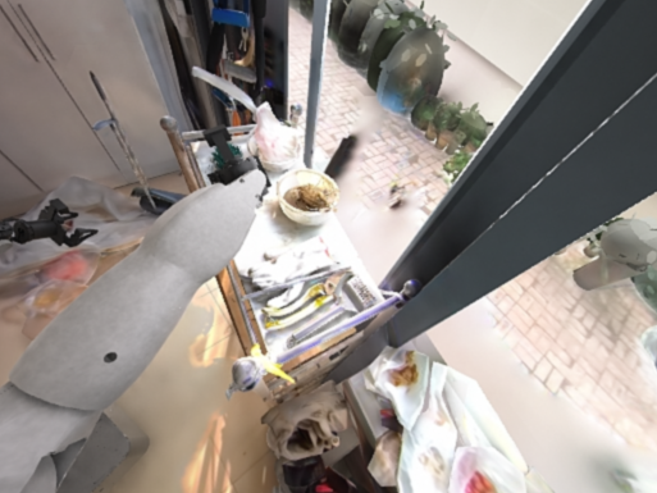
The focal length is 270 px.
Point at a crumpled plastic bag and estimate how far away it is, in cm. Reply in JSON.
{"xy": [282, 145], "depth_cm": 66.0}
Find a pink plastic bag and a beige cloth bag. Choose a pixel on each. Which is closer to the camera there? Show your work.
Pink plastic bag: pixel (64, 270), depth ≈ 141.2 cm
Beige cloth bag: pixel (291, 427), depth ≈ 74.8 cm
Compare the depths: 74.8 < 141.2
Answer: beige cloth bag
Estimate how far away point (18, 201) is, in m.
1.58
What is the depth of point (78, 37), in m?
1.25
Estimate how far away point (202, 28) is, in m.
1.33
